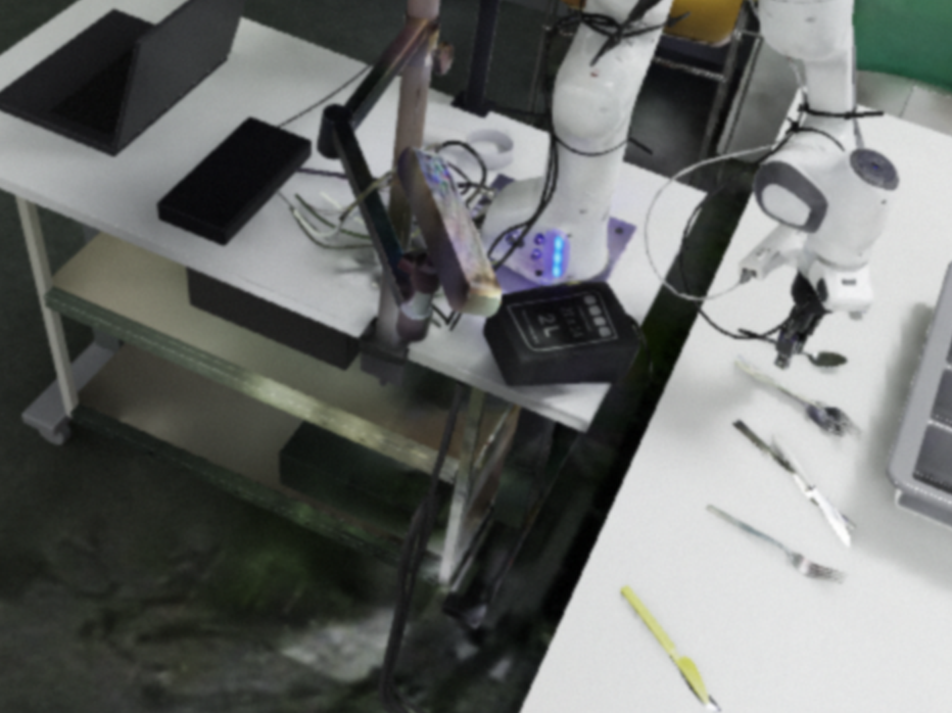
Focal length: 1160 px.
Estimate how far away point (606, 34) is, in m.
1.533
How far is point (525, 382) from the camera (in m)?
1.663
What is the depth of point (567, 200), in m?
1.710
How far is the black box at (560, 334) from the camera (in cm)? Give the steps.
Physical size ~ 23.7 cm
Edge pixels: (486, 339), (642, 330)
Size in pixels = sqrt((642 - 486)**2 + (339 - 330)**2) = 156 px
Depth = focal length * physical size / size in pixels = 1160 * 23.7 / 156 = 176.2 cm
